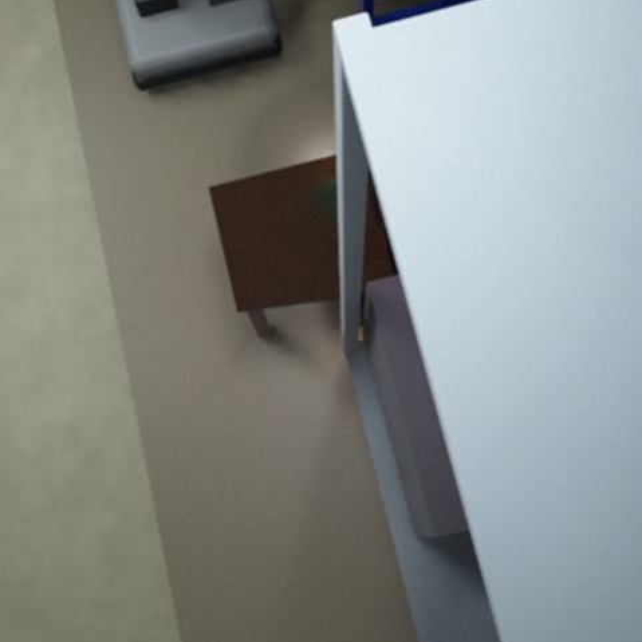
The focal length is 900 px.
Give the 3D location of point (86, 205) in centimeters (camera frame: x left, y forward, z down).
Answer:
(75.7, 287.2, -37.3)

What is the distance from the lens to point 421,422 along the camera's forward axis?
2010mm

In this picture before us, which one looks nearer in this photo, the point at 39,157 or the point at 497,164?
the point at 497,164

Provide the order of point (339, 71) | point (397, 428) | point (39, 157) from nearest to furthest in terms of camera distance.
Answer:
point (339, 71) < point (397, 428) < point (39, 157)

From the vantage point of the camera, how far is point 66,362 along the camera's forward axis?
9.053 feet

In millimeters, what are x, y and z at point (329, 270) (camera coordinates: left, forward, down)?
(-19, 2353, -132)

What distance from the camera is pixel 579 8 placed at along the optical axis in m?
0.986

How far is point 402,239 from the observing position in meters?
0.936

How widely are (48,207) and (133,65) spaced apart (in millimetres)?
528

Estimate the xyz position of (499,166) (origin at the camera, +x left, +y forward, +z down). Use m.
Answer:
(-0.182, 0.950, -0.158)

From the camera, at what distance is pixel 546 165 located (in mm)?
948

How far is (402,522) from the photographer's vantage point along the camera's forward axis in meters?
2.539

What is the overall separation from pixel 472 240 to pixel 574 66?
0.713ft

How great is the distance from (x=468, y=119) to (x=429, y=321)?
8.63 inches

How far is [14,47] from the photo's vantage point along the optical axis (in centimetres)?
300.6

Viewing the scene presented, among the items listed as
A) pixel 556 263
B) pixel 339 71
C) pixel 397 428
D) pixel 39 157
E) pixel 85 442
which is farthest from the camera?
pixel 39 157

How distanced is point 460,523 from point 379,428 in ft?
2.178

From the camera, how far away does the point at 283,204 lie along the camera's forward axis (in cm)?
239.7

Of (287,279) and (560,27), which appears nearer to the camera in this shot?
(560,27)

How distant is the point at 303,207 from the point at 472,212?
1480 mm

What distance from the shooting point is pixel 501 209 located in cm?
93.9

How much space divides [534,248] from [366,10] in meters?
1.477

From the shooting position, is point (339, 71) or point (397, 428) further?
point (397, 428)
